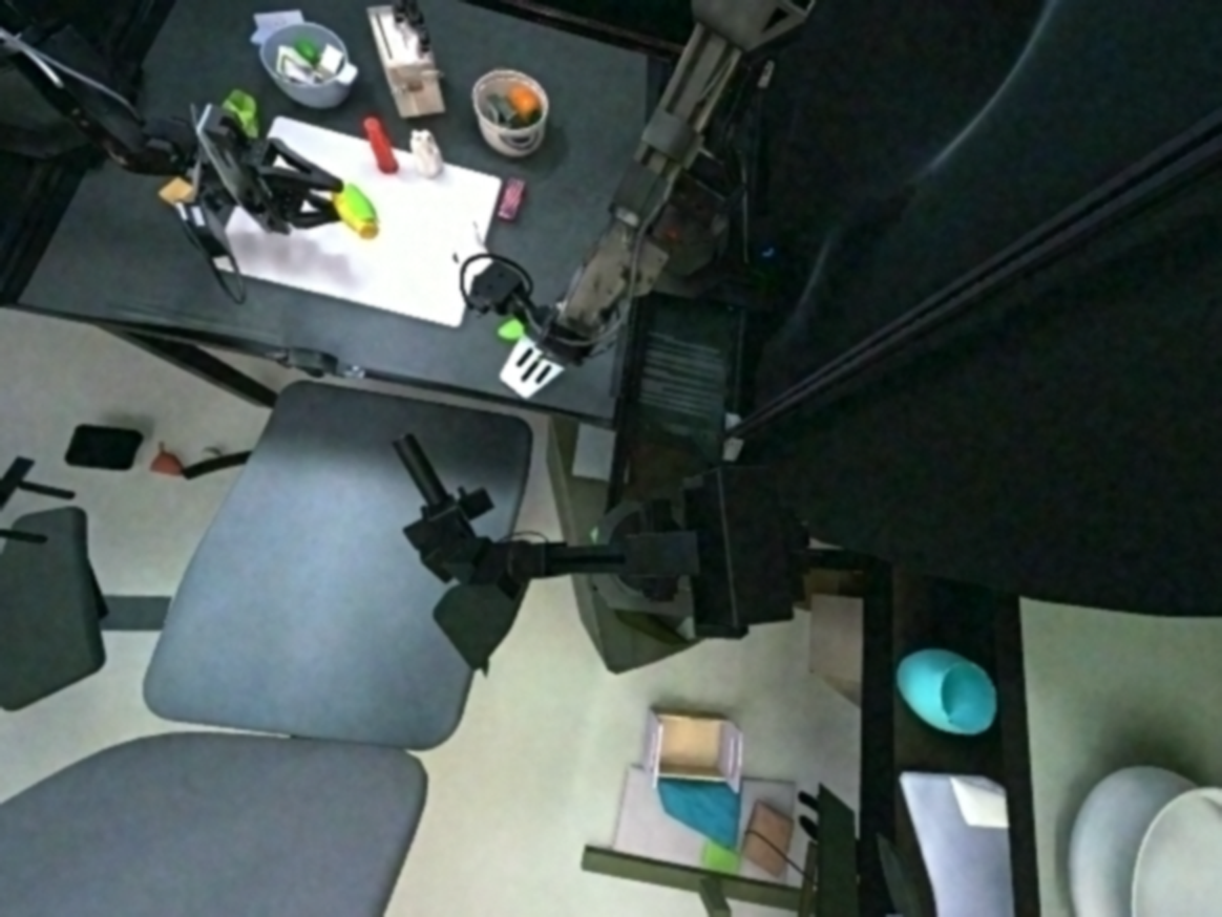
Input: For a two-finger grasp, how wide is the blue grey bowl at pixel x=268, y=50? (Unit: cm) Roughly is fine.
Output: 12 centimeters
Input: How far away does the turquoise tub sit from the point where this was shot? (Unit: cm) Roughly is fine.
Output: 59 centimeters
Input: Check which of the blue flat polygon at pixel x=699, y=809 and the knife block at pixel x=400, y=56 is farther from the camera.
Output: The blue flat polygon
